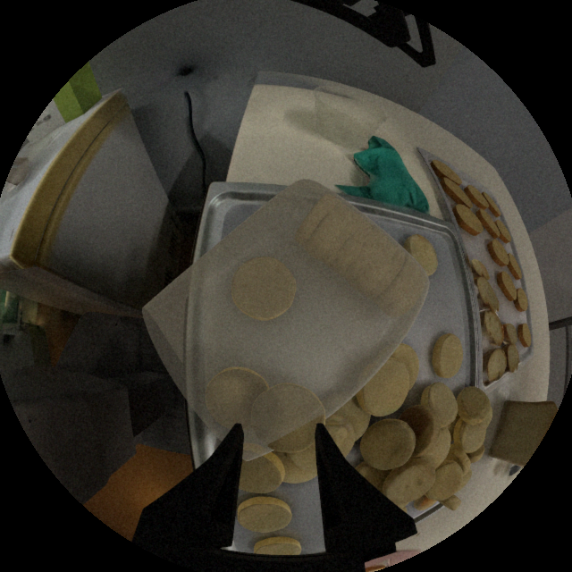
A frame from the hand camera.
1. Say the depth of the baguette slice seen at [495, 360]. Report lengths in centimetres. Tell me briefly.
Looks like 18.1 cm.
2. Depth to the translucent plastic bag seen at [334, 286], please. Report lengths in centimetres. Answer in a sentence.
That's 12.8 cm.
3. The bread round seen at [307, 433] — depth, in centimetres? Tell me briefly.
Maybe 11.4 cm.
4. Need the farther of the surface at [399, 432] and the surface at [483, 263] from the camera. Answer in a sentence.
It's the surface at [483, 263].
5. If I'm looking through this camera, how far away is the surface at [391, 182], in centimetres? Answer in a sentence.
I'd estimate 21.9 cm.
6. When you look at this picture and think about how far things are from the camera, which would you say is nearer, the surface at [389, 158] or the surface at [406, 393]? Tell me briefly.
Closer: the surface at [406, 393]
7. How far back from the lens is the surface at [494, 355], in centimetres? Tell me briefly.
Around 18.2 cm.
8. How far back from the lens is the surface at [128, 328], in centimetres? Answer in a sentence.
It's roughly 52.7 cm from the lens.
